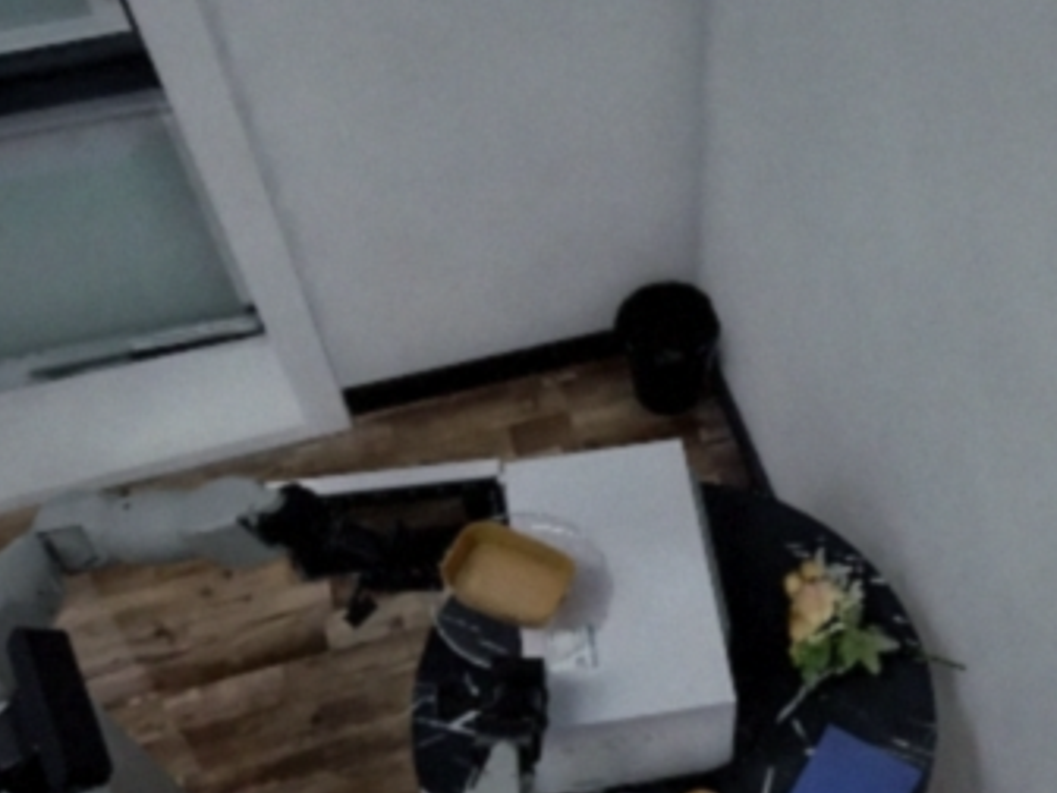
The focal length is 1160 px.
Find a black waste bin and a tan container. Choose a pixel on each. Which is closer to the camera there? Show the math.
Black waste bin: pixel (677, 350), depth ≈ 305.2 cm
Tan container: pixel (498, 558), depth ≈ 159.2 cm
Comparison: 159.2 < 305.2
Closer: tan container
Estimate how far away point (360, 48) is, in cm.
218.1
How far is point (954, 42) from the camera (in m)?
1.402
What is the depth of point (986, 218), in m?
1.434
